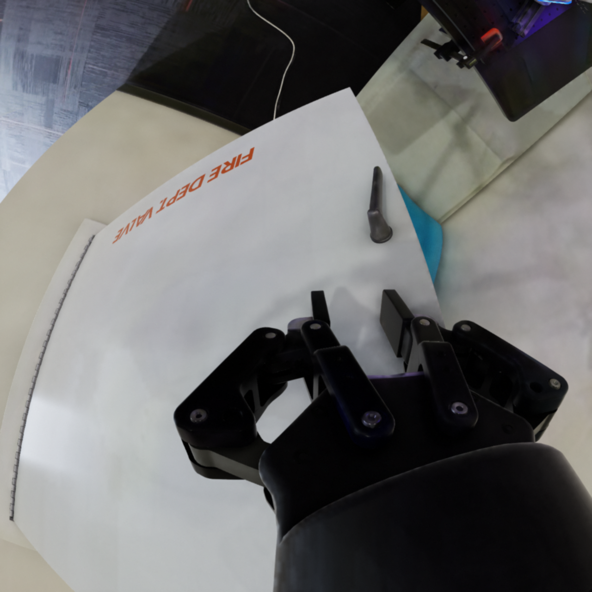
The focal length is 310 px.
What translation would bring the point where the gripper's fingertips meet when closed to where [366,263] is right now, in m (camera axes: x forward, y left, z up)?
(0.031, -0.015, 0.027)

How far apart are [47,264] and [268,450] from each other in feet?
2.44

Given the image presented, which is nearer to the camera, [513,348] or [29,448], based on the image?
[513,348]

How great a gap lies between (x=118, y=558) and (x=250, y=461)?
0.790 feet

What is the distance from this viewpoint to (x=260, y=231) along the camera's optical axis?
279mm

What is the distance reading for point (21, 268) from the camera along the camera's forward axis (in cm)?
49.4

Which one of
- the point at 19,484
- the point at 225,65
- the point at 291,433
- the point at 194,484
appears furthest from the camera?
the point at 225,65

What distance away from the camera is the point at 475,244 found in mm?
1032

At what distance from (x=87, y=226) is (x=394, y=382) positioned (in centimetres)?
80.0

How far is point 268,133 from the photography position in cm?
40.9

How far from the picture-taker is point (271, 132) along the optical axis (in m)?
0.41

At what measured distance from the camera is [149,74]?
99.5 centimetres

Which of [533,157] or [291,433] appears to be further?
[533,157]

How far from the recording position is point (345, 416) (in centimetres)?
7.6

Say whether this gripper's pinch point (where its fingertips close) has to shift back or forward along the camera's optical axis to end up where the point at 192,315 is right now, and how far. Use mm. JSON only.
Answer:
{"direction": "forward", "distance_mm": 92}

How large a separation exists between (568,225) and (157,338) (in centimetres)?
112.2

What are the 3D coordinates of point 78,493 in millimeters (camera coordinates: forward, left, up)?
(219, 232, -211)

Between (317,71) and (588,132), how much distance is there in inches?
43.47

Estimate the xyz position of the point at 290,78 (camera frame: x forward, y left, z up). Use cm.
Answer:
(107.9, 2.5, 93.0)

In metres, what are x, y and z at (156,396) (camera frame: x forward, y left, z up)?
(0.233, 0.119, -0.086)

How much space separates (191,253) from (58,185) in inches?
27.11

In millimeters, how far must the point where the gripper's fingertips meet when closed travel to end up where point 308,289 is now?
50

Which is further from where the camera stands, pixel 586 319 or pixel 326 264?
pixel 586 319

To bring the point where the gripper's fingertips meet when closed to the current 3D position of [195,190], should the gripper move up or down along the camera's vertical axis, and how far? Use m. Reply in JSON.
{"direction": "up", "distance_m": 0.160}

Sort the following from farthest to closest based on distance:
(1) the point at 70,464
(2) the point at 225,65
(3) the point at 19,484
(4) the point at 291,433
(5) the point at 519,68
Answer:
(2) the point at 225,65 > (5) the point at 519,68 > (3) the point at 19,484 > (1) the point at 70,464 > (4) the point at 291,433

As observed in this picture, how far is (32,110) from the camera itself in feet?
3.21

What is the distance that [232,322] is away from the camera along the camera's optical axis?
23.4 centimetres
